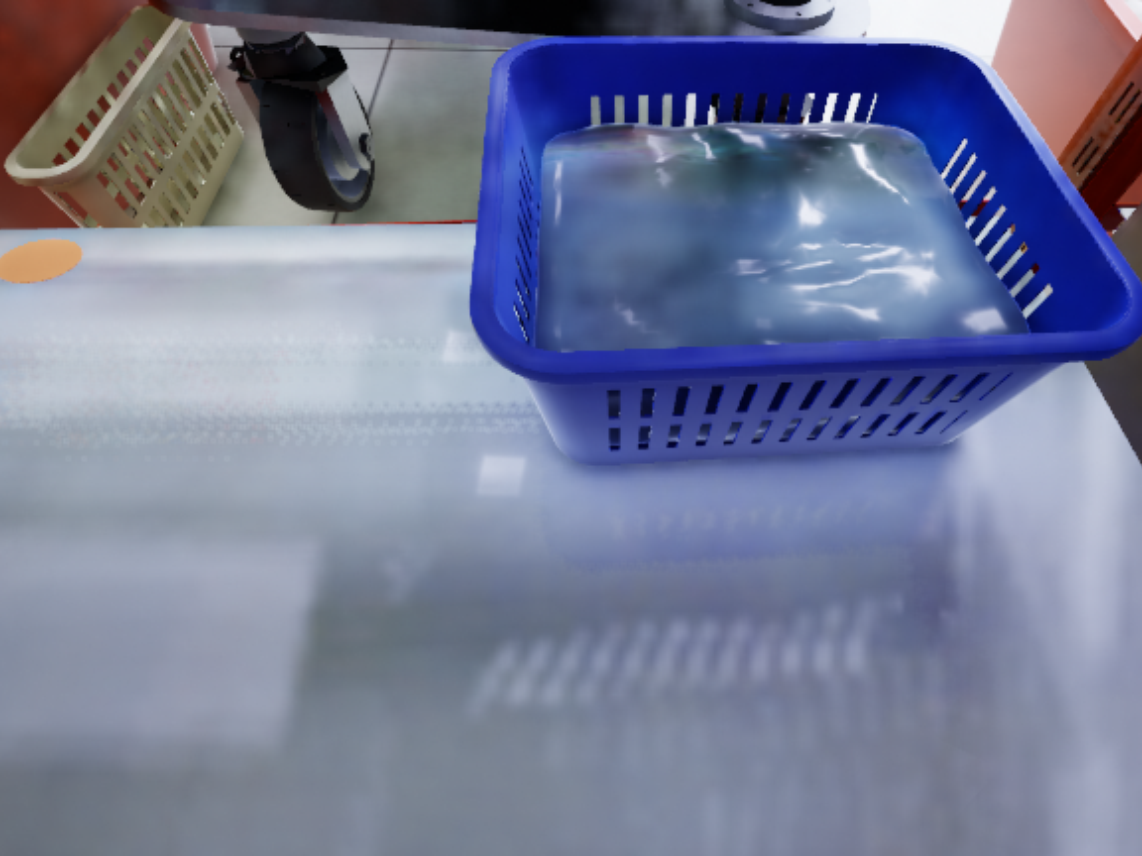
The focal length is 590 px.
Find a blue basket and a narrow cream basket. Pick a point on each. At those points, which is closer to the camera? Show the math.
Blue basket: pixel (1095, 320), depth ≈ 28.3 cm
Narrow cream basket: pixel (197, 175), depth ≈ 65.8 cm
Compare the depths: 28.3 < 65.8
Closer: blue basket
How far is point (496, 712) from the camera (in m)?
0.276
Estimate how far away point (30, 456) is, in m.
0.335
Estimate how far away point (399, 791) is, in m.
0.258
